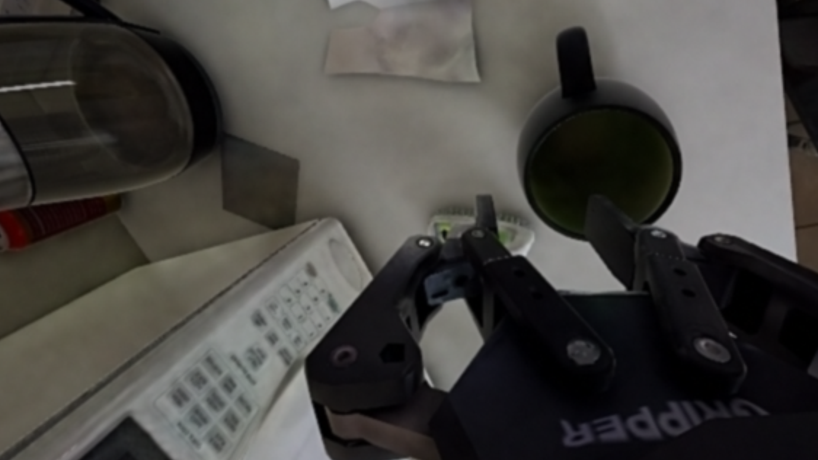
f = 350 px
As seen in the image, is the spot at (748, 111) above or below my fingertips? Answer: The spot at (748, 111) appears above the fingertips in the image.
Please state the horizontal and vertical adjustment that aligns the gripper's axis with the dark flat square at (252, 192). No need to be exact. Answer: It's 12 inches to the left and 4 inches down in the gripper's frame.
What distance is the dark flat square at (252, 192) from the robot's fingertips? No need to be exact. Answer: About 15 inches.
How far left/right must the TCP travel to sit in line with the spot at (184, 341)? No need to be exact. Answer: Estimate: 9 inches to the left.
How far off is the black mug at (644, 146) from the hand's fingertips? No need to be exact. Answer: I'd put it at 6 inches.
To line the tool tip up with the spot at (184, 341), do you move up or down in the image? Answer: I'd say down.
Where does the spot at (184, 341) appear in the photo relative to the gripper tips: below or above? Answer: The spot at (184, 341) appears below the gripper tips in the photo.
